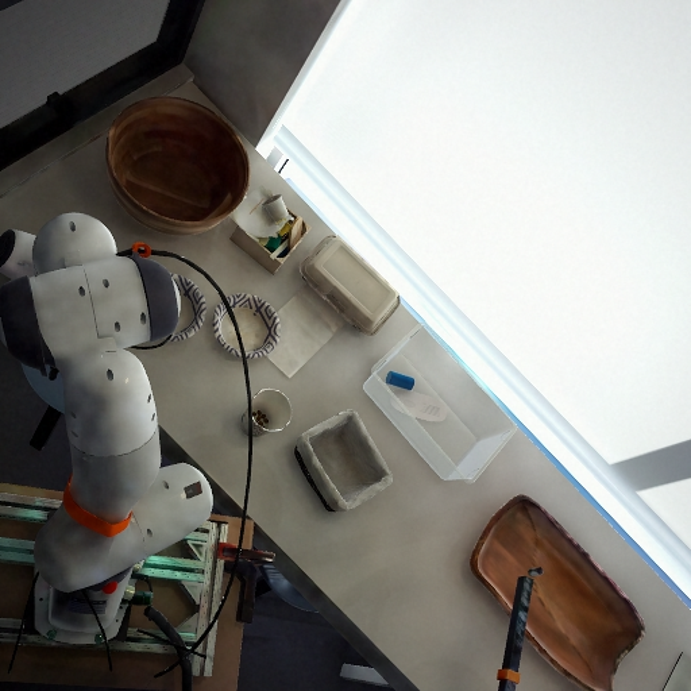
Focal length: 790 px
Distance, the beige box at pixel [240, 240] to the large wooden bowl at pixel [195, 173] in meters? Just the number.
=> 0.2
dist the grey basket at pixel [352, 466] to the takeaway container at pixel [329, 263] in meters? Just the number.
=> 0.5
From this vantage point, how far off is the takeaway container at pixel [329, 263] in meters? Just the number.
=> 1.8
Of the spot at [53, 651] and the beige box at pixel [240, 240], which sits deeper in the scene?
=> beige box at pixel [240, 240]
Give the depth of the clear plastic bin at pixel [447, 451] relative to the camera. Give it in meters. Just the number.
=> 1.8
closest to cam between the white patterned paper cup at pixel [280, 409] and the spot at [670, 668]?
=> white patterned paper cup at pixel [280, 409]
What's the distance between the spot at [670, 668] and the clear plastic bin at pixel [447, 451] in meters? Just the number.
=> 0.8
